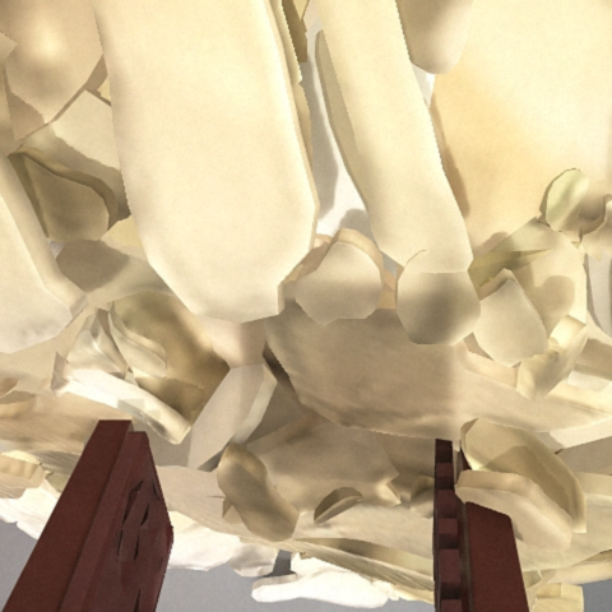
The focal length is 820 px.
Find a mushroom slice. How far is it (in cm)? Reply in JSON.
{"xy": [288, 481], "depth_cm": 11.4}
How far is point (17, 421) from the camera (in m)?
0.126
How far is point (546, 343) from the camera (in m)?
0.082
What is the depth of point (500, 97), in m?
0.083
